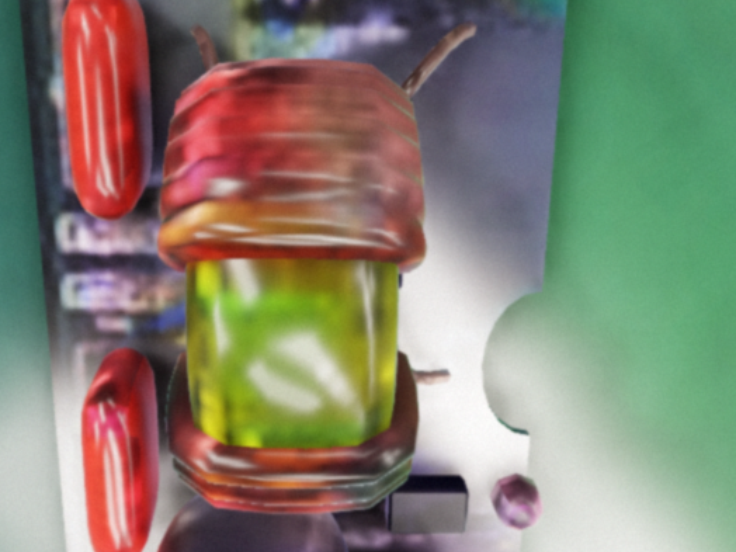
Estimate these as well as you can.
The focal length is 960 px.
what is distance of the circuit board at <245, 288> to the camera Answer: about 7.4 centimeters
For this image, is point <639, 34> less than 8 centimeters away from the camera? Answer: no
point <516, 391> or point <365, 290> nearer to camera Answer: point <365, 290>
Work out how far point <76, 488> is from the camera's viewpoint. Answer: about 12.5 centimeters
Find how much deeper point <663, 450> is than point <471, 13> in this image. Answer: about 2.5 centimeters
Depth estimate for point <700, 485>, please. Answer: about 13.7 centimeters
